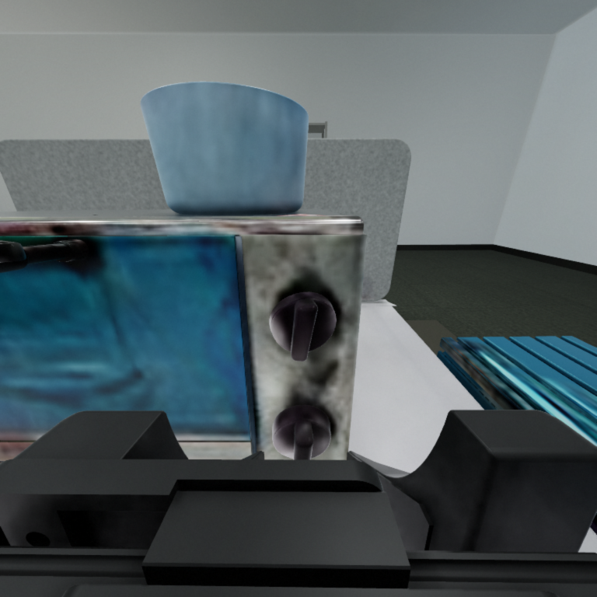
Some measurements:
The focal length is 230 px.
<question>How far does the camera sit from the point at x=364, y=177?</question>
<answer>around 0.444 m</answer>
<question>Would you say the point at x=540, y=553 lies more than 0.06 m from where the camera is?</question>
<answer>no</answer>
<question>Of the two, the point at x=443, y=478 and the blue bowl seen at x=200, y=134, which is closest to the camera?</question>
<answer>the point at x=443, y=478</answer>
